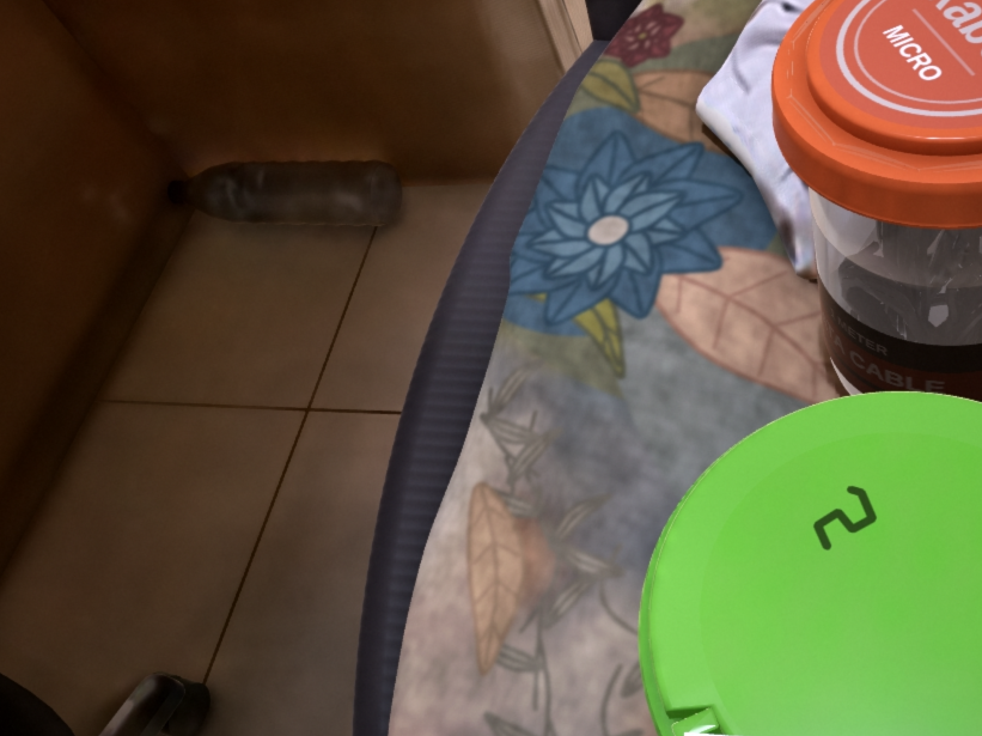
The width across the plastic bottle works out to 0.08 m.
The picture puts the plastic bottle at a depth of 1.26 m.
